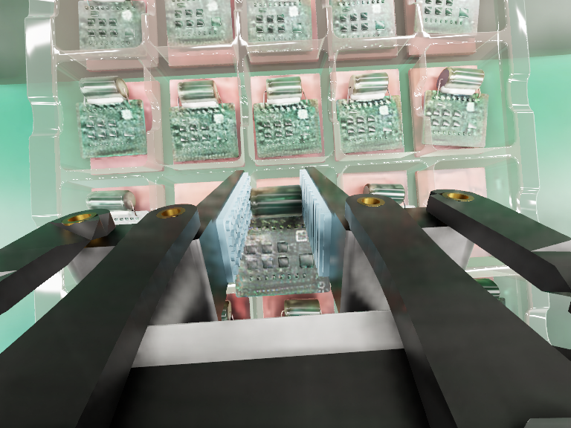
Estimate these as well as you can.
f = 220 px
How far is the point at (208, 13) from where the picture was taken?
About 175 mm
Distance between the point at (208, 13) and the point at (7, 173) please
About 210 mm
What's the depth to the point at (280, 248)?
About 118 mm
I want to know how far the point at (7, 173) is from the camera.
About 180 mm
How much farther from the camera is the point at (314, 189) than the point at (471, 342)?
About 63 mm
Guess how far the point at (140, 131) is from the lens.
About 173 mm
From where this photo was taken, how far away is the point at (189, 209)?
About 51 mm
